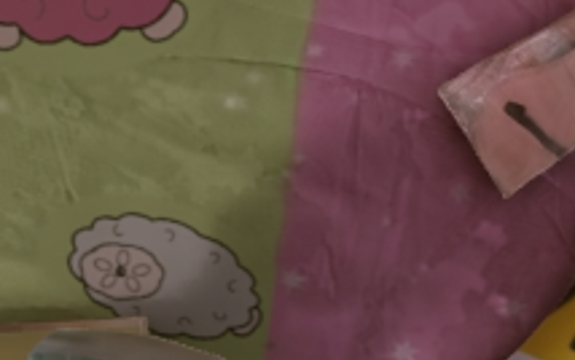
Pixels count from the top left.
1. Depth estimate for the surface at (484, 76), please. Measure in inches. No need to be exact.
10 in
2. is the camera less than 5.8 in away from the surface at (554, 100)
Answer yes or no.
no
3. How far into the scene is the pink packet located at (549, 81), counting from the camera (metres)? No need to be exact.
0.26 m
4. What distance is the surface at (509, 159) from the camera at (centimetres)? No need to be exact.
26 cm
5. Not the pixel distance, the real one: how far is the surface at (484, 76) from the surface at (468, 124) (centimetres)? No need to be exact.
2 cm
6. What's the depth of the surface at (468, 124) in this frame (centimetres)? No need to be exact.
26 cm
